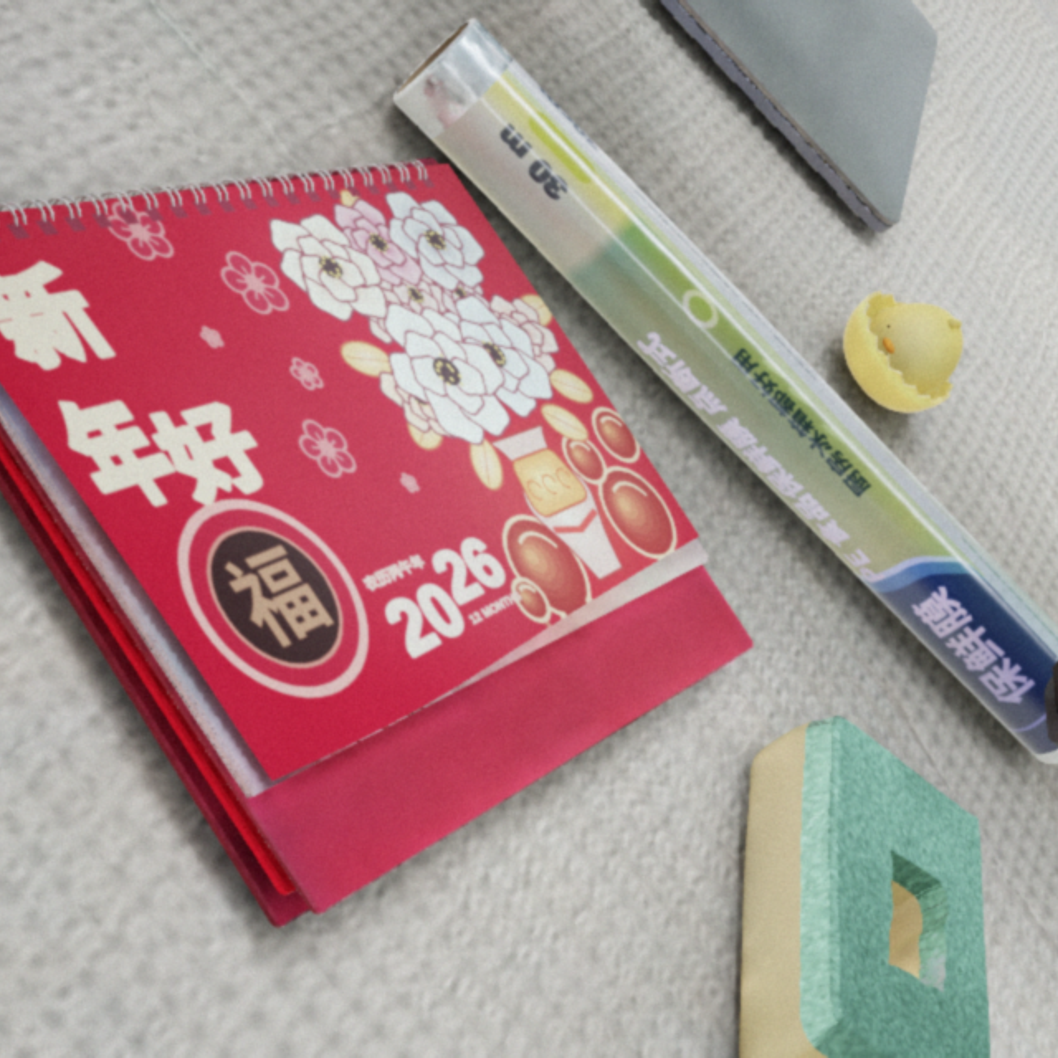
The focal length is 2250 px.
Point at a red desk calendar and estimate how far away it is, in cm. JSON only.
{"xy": [352, 576], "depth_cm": 50.6}
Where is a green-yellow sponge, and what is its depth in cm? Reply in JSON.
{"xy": [824, 972], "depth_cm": 55.0}
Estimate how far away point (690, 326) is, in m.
0.673
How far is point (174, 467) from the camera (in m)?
0.483
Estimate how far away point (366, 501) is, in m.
0.525
